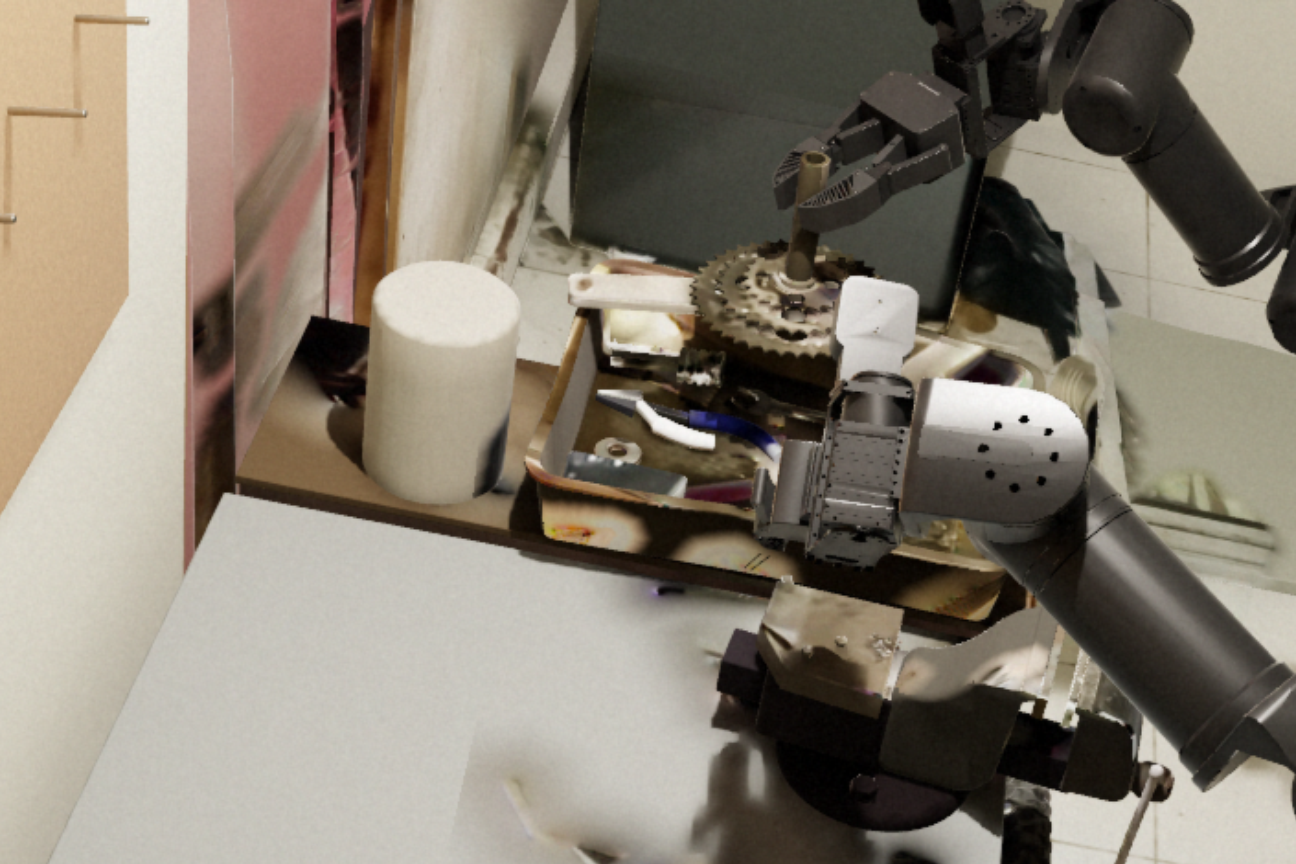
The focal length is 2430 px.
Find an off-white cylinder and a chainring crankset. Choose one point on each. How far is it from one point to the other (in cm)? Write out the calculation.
Off-white cylinder: at (429, 440), depth ≈ 183.2 cm
Chainring crankset: at (738, 296), depth ≈ 193.9 cm
Offset across the image ≈ 25.4 cm
Depth offset = 193.9 - 183.2 = 10.7 cm
Distance = √(offset across the image² + depth offset²) = √(25.4² + 10.7²) = 27.6 cm
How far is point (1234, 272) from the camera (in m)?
2.029
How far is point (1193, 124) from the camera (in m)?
1.964
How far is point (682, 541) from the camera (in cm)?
185.8
